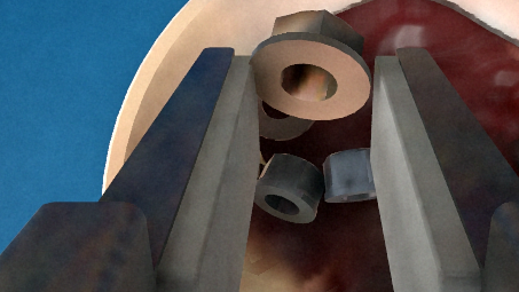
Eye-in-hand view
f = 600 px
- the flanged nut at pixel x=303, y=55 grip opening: 1.5 cm
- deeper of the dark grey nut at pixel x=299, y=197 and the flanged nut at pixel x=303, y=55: the dark grey nut
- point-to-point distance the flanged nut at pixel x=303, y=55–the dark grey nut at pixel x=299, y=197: 5.1 cm
